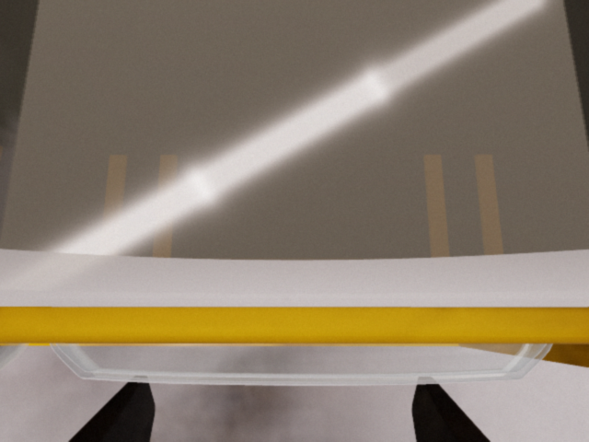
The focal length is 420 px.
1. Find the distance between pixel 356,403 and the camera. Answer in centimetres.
18.3
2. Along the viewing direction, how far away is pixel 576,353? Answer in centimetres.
9.7
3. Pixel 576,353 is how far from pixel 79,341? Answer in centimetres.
10.6
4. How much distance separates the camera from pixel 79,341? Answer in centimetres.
7.5
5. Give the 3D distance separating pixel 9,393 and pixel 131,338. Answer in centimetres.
15.6
